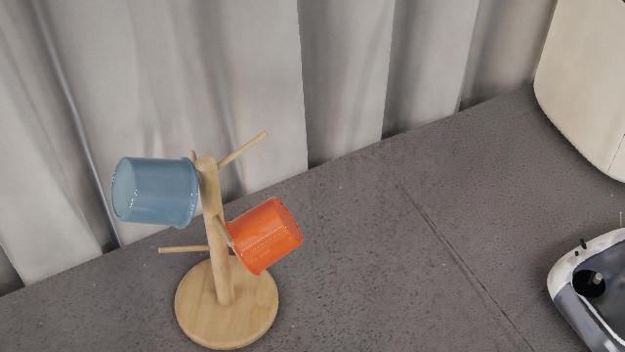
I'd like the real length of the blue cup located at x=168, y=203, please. 3.7 inches.
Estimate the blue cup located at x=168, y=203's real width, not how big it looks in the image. 2.6 inches.
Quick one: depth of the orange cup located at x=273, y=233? 37.9 inches.
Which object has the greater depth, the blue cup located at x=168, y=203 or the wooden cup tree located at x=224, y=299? The wooden cup tree.
